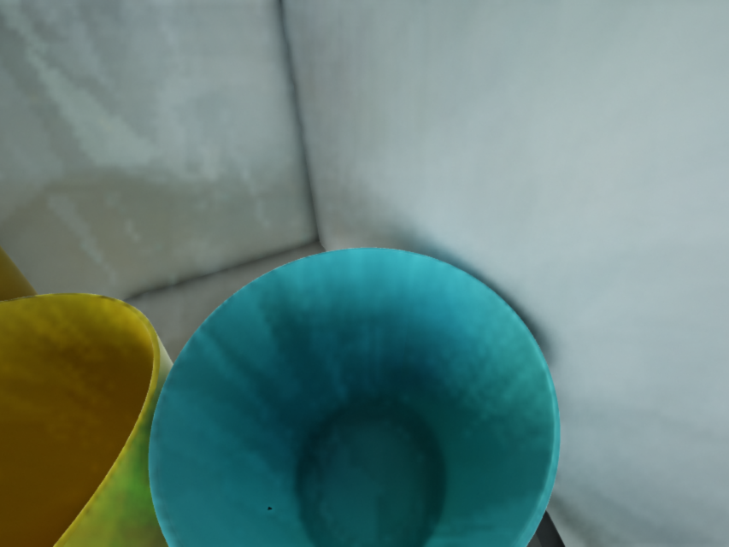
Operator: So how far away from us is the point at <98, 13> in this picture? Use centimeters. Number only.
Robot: 13.0
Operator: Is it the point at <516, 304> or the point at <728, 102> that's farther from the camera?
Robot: point at <516, 304>
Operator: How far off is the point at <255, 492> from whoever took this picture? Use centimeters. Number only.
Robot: 7.8
